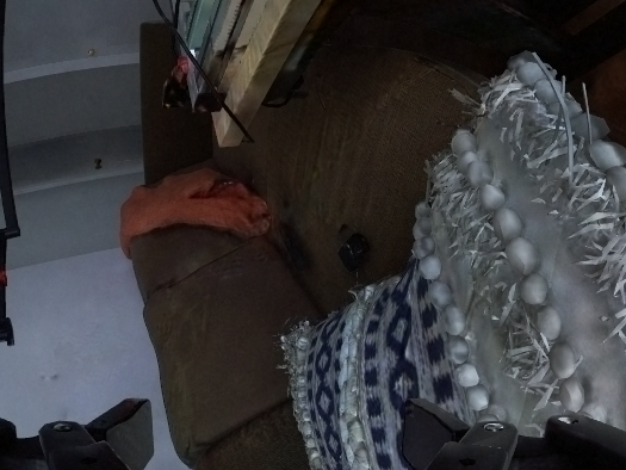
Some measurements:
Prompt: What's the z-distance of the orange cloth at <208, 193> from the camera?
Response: approx. 46.3 in

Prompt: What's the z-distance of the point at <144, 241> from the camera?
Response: approx. 48.6 in

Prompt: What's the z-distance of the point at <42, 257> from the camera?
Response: approx. 57.4 in

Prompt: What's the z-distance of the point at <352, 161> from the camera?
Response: approx. 26.4 in

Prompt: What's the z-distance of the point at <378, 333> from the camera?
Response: approx. 10.9 in

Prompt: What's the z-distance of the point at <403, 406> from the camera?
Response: approx. 8.8 in

